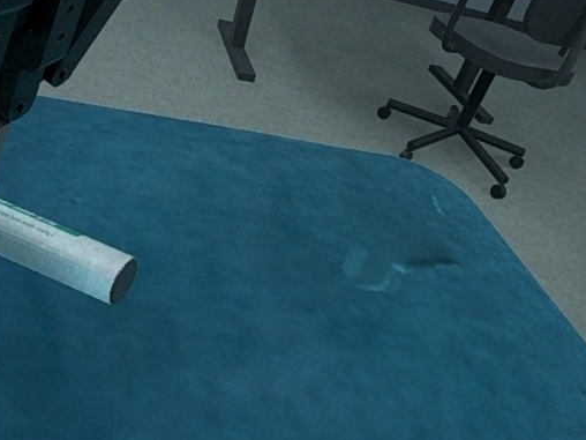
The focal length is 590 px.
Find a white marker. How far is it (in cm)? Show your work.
Location: (55, 251)
Endpoints: (25, 266), (46, 219)
Apparent size = sqrt((46 - 25)**2 + (266 - 219)**2) = 51 px
Physical size ~ 1.6 cm
Distance = focal length * physical size / apparent size = 590 * 1.6 / 51 = 18.5 cm
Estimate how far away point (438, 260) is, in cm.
37.4
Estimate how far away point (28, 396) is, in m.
0.219
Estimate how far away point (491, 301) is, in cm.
35.4
